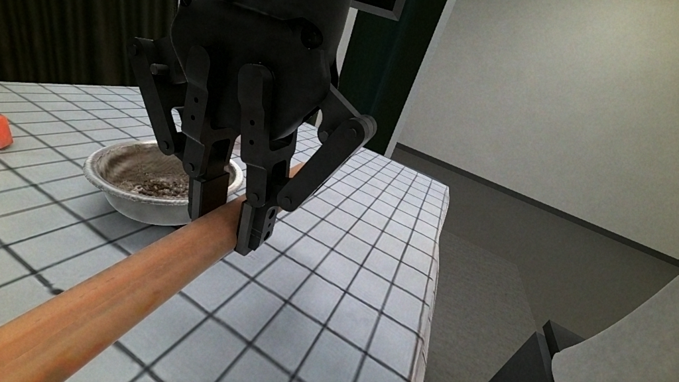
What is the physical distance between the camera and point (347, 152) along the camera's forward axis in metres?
0.118

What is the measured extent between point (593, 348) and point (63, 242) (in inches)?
18.12

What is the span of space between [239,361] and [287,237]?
0.147 metres

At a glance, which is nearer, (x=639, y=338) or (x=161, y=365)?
(x=161, y=365)

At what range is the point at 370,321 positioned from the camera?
252mm

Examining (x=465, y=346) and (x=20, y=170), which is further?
(x=465, y=346)

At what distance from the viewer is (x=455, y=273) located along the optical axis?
1642 millimetres

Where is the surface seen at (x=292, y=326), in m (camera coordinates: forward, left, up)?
(0.224, 0.038, -0.110)

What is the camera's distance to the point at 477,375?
1.069 m

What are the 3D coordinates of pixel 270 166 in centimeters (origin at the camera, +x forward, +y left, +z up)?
(13.7, 3.4, 1.2)

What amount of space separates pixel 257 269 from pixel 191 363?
3.76 inches

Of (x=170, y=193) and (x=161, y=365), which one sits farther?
(x=170, y=193)

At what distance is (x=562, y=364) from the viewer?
0.839 ft

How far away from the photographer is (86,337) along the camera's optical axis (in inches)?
3.59

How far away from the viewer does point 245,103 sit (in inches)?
4.69

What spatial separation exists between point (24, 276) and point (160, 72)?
18.7 cm

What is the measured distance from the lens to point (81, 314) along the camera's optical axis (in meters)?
0.093
